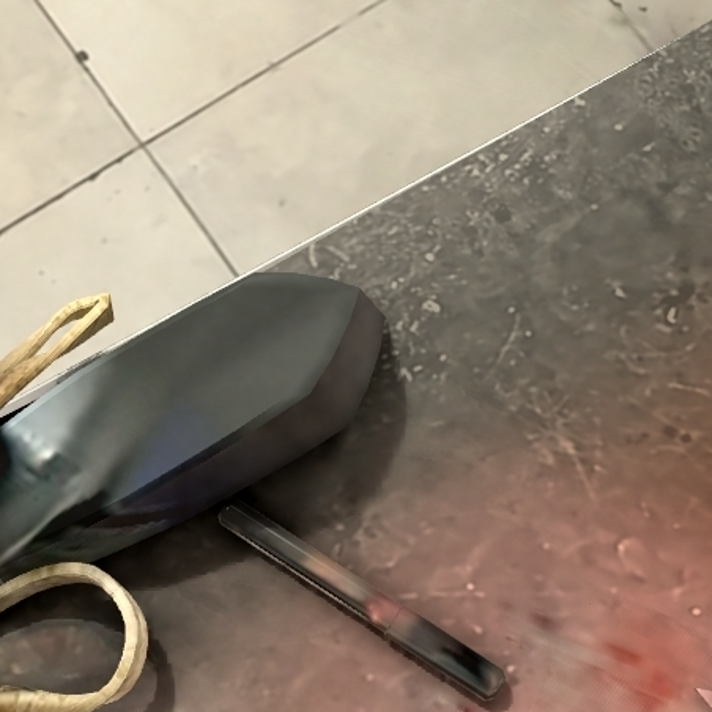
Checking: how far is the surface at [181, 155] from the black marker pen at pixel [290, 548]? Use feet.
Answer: about 4.2 ft
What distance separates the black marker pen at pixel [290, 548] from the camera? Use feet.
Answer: about 2.0 ft
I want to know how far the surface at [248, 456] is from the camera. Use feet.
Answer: about 1.9 ft
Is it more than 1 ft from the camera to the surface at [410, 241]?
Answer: yes
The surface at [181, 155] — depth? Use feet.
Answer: about 6.0 ft
